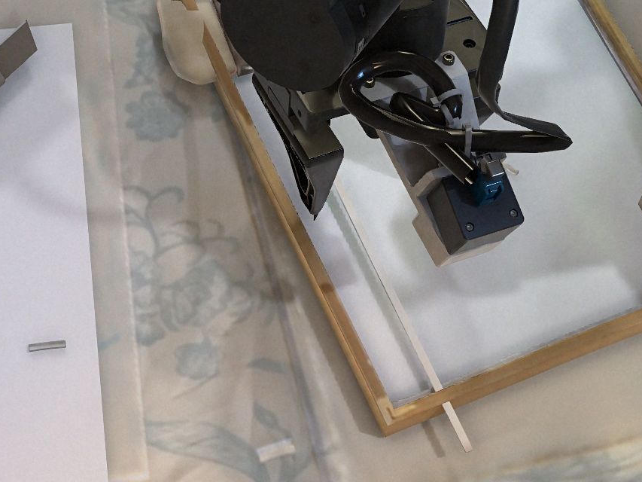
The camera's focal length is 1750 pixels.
Q: Give the 3D distance separating the point at [351, 294] and the wooden framed white board at [418, 407]. Tell me briefly.
A: Roughly 70 mm in a straight line.
Q: Of the point at [528, 32] and the point at [397, 114], which one is farther from the camera? Tell me briefly.
A: the point at [528, 32]
Q: How much distance separates the camera from the wooden framed white board at [418, 407]? Tell me briefly.
A: Somewhere near 827 mm.
Q: What's the depth to the point at [470, 26]? Tell me briefly.
A: Approximately 813 mm.
Q: How much farther from the camera is the point at [67, 349] than the point at [329, 43]? Tell me briefly.
A: 178 mm behind.
